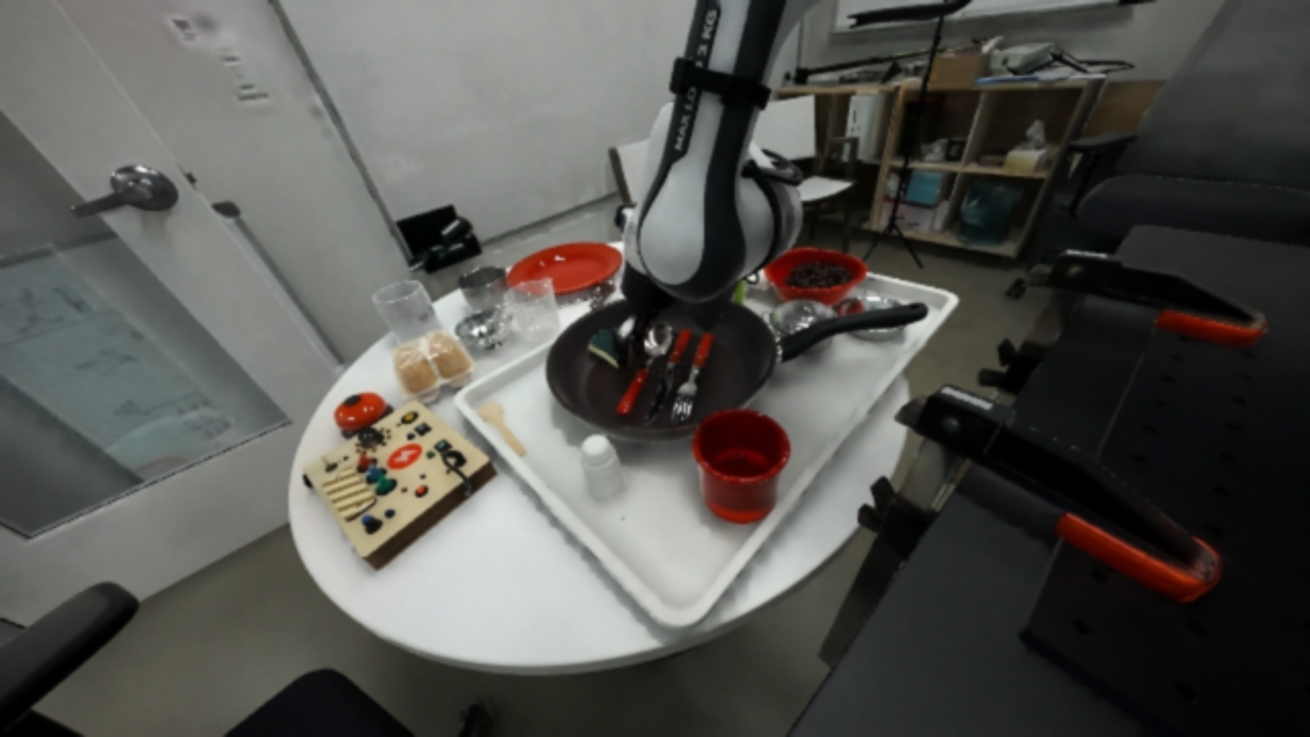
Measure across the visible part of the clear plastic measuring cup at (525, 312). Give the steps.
True size ≈ 10.1 cm
Edges: (493, 318), (556, 307)
Apparent size = √((556 − 493)² + (318 − 307)²) = 64 px
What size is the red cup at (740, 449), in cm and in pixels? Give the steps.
True size ≈ 11.2 cm
Edges: (740, 409), (740, 523)
Apparent size = 523 − 409 = 114 px
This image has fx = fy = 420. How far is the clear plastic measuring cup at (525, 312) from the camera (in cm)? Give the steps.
Distance from the camera = focal length × true size ÷ apparent size = 420 × 10.1 ÷ 64 = 66.3 cm
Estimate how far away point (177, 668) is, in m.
1.069
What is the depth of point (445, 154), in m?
1.440
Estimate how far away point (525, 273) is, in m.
0.934
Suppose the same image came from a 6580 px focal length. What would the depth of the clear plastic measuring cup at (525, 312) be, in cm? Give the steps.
Distance from the camera = focal length × true size ÷ apparent size = 6580 × 10.1 ÷ 64 = 1038.4 cm
